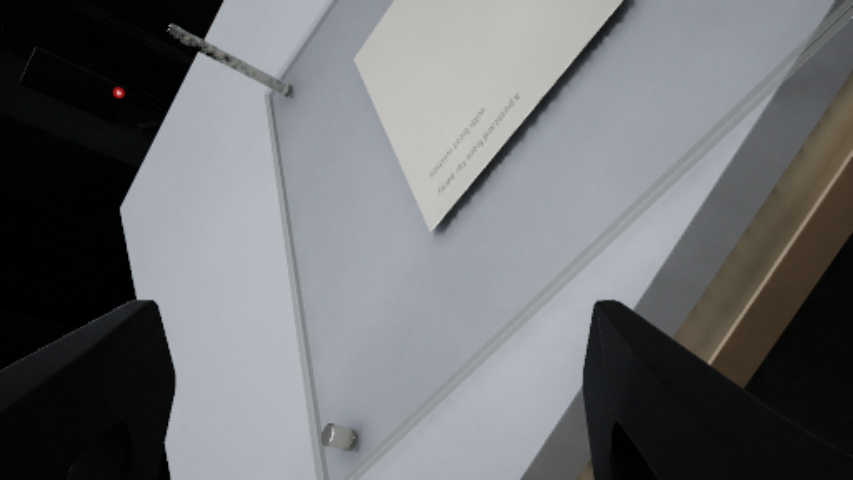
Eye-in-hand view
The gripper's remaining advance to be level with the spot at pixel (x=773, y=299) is 2.6 inches.
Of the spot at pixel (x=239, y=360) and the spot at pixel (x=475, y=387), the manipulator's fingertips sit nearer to the spot at pixel (x=475, y=387).
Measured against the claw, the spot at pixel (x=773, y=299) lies right.
